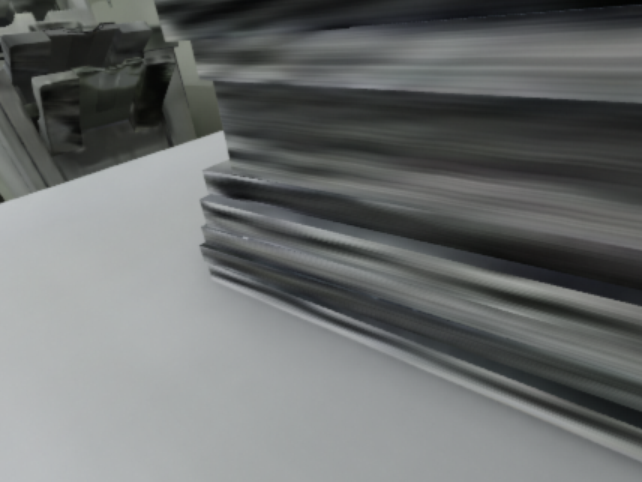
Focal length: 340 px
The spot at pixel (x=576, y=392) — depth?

97 mm

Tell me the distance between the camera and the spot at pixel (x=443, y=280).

104 mm

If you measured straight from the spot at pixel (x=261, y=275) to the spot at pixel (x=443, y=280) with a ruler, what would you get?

79 mm

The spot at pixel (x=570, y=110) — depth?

75 mm

